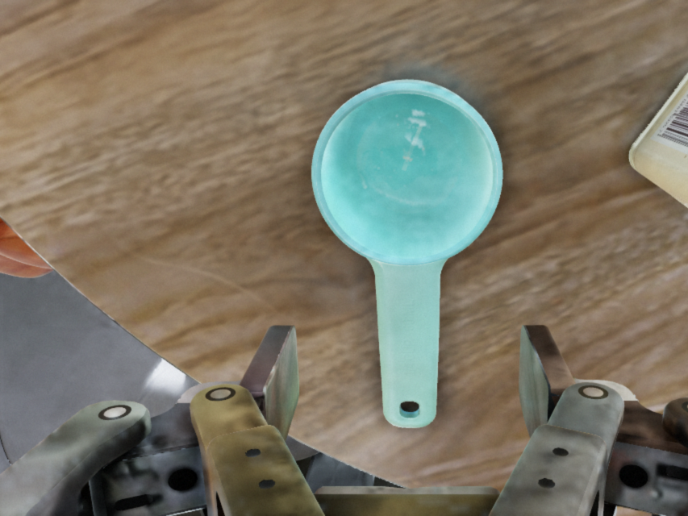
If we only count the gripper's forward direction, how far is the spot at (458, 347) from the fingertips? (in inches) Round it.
3 in.

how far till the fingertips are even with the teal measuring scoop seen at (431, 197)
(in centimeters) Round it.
8 cm.

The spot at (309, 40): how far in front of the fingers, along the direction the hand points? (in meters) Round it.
Roughly 0.08 m.

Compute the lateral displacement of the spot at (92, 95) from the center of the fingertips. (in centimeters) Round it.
12 cm to the left, approximately.

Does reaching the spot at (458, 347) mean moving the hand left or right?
Easy: right.

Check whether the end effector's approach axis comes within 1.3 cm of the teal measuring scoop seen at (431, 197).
no

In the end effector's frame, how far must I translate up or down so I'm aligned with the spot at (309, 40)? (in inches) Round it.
Move 3 in up.

